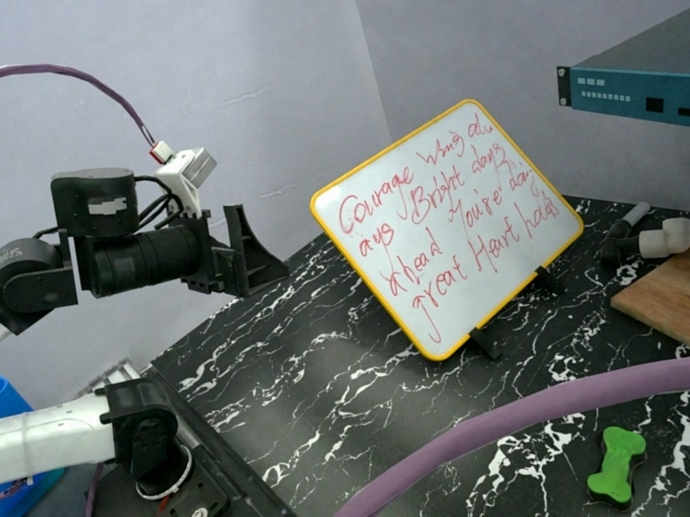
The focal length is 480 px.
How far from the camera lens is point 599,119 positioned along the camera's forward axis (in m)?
0.772

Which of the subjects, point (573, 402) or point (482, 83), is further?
point (482, 83)

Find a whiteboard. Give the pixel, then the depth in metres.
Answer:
[497, 221], 0.701 metres

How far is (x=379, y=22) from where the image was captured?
0.970 m

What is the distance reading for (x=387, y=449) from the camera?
21.88 inches

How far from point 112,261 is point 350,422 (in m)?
0.341

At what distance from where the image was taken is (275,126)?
3.091ft

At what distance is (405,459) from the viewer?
12.8 cm

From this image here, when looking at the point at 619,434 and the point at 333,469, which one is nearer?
the point at 619,434

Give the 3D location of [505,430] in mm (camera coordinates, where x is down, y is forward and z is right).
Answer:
(41, 115, 38)

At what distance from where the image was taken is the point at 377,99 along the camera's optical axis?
42.67 inches

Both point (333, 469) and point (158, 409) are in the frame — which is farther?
point (333, 469)

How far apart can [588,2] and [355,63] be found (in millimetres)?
464

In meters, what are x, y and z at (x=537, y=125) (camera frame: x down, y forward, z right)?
(-0.233, 0.852, 0.337)

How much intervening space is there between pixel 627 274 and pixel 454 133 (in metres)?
0.315

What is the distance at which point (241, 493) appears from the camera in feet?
1.844

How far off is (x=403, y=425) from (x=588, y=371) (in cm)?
22.4

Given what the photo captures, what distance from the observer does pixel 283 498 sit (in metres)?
0.541
